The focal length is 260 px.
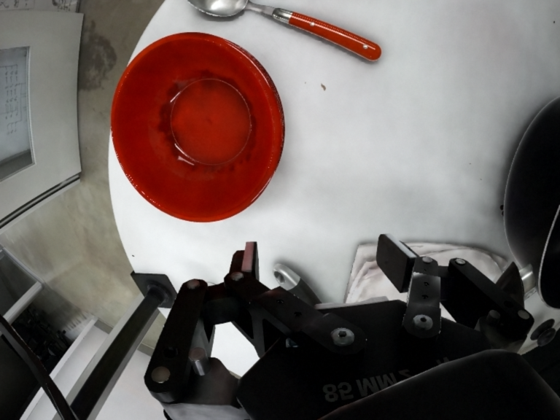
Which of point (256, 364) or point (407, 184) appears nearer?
point (256, 364)

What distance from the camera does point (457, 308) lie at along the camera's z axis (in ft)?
0.326

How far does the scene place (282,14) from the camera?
18.7 cm

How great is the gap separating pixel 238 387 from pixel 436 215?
0.278 m

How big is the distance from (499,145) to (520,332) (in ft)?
0.785

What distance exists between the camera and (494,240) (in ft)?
0.842

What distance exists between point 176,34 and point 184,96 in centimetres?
7.8

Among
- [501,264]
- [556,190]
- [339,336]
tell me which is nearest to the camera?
[339,336]

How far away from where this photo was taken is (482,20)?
153mm

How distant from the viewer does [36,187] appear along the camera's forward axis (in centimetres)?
91.9

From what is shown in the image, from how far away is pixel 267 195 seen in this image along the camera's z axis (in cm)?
28.6

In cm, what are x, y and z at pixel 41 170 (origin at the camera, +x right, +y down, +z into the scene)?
(-121.0, -19.8, 93.1)

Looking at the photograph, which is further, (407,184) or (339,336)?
(407,184)

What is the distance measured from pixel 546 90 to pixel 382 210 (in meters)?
0.256

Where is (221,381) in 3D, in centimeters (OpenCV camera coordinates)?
(-1.7, 5.0, 6.4)

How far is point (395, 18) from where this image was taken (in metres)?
0.178

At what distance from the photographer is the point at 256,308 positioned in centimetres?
8.6
